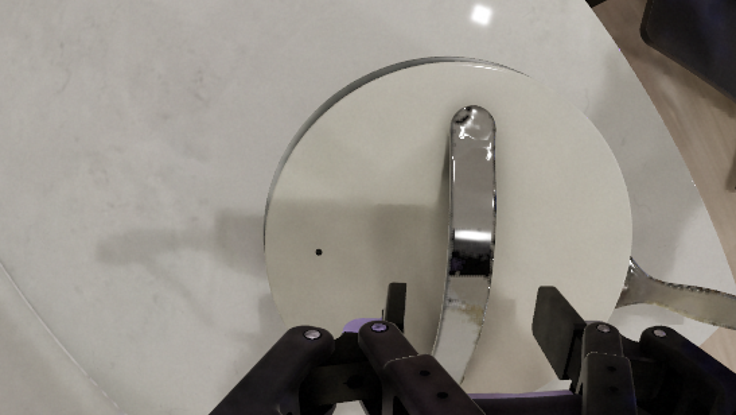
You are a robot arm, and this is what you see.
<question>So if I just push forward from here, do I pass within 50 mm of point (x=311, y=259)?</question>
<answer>no</answer>
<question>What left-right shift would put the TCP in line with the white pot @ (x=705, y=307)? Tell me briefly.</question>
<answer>From here, 179 mm right.</answer>
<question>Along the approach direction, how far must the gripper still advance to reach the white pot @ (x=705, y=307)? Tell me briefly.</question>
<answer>About 57 mm.</answer>
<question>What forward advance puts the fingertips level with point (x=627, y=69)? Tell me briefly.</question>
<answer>169 mm in the pointing direction.</answer>
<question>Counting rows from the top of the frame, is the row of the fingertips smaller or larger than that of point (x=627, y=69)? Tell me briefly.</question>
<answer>The row number is larger for the fingertips.</answer>
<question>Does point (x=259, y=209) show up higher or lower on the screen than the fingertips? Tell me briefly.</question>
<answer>In the 2D image, point (x=259, y=209) appears higher than the fingertips.</answer>
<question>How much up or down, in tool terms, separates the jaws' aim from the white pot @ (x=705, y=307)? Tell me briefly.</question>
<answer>Just 43 mm down.</answer>
